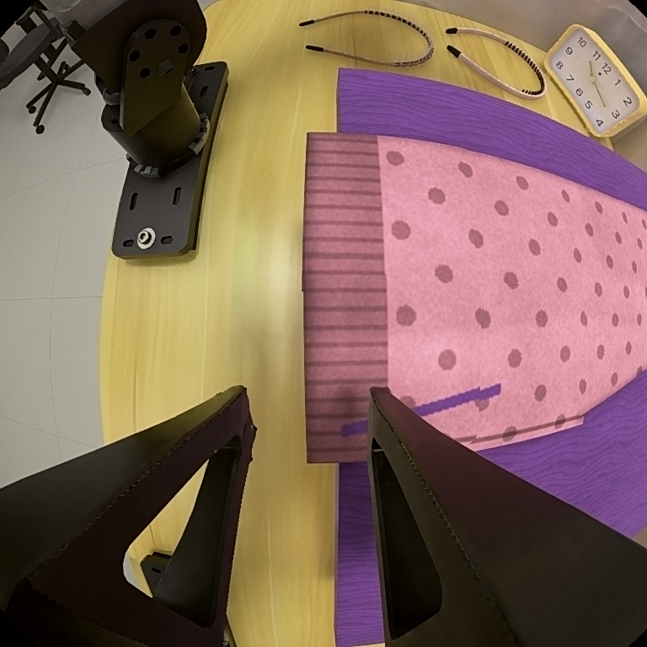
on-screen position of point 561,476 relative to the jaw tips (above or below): below
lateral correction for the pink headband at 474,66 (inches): 6.8 right
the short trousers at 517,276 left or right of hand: right
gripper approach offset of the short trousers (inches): 2.2
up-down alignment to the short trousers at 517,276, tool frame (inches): 1.0 up
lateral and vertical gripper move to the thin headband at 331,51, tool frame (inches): 0.2 right / 8.7 up
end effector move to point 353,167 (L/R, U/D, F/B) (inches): 0.6 right / 2.6 up / 2.8 forward
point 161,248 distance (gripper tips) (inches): 6.9
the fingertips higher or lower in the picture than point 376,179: lower
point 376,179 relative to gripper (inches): 1.0 right / 2.4 up / 2.7 forward
